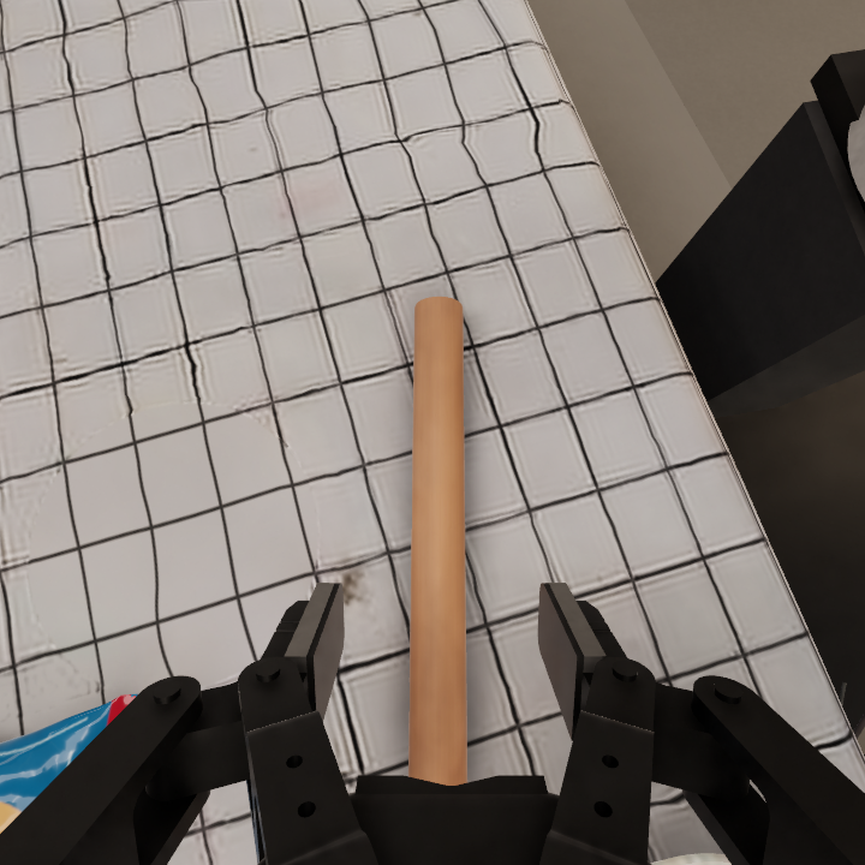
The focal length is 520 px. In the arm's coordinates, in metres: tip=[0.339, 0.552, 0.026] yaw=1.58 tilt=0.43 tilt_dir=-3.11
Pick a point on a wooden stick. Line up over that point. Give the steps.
Wooden stick: pixel (431, 570)
Where the gripper would land: (438, 592)
Offset right in the picture ≈ -0.003 m
Offset up in the picture ≈ 0.010 m
Picture right, in the arm's axes = (cos(yaw), sin(yaw)) = (cos(1.58), sin(1.58)) = (-0.009, 1.000)
Picture up, in the arm's axes = (-sin(yaw), cos(yaw)) = (-1.000, -0.009)
Move = offset right × picture right + offset up × picture up = -0.003 × (-0.009, 1.000) + 0.010 × (-1.000, -0.009) = (-0.010, -0.003) m
Target = tip + move = (0.339, 0.552) + (-0.010, -0.003) = (0.329, 0.549) m
Length of the move = √((-0.010)² + (-0.003)²) = 0.010 m
Lined up before moving (within 0.02 m)? 0.010 < 0.02, so yes
